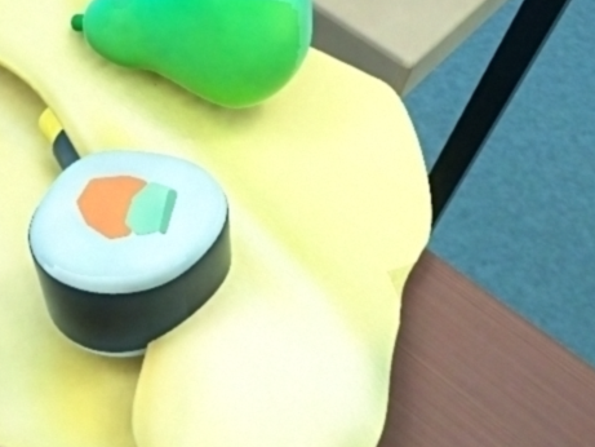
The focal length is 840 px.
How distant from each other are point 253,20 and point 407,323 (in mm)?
80

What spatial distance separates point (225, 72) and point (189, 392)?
7.3cm

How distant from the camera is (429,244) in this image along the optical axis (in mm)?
1151

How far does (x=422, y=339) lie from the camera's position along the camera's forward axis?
204 mm

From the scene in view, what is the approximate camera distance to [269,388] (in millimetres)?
157

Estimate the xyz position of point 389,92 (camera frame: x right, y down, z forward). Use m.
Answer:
(0.025, -0.036, 0.235)

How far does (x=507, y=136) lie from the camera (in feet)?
4.344

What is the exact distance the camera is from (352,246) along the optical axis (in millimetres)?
200

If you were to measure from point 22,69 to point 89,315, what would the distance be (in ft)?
0.240

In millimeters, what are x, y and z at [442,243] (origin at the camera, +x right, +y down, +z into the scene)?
(196, 27, 1158)

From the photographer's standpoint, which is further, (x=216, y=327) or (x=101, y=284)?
(x=216, y=327)

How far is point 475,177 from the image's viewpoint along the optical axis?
1.251 meters

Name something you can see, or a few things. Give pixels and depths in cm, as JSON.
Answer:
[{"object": "sushi roll", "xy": [109, 297], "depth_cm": 14.4}, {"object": "green pear", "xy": [247, 25], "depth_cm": 18.2}]

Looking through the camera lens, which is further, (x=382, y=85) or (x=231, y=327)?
(x=382, y=85)

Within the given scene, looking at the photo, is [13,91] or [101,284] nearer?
[101,284]

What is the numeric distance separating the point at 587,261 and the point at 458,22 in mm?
950

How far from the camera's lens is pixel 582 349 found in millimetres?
1103

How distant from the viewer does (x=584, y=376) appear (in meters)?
0.208
